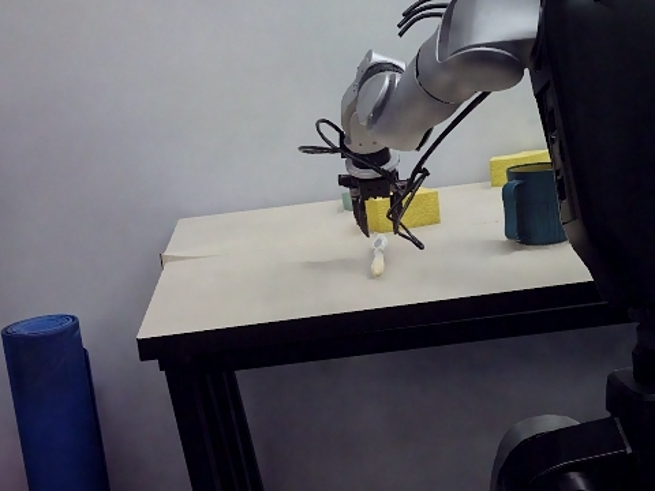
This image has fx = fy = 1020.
Looking through the camera, pixel column 542, row 172 is about 4.2 ft away.
Pixel column 485, row 111 appears at a camera distance of 6.1 ft.
Weighing pixel column 194, row 41 against pixel column 197, row 330 for camera distance, the nearer is pixel column 197, row 330.
